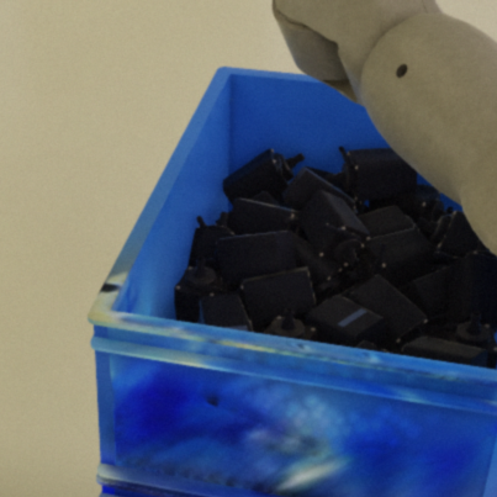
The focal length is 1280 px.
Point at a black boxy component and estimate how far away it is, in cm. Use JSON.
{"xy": [334, 221], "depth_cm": 123.3}
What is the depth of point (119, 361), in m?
1.05
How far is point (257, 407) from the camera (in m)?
1.03
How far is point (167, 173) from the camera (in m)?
1.18
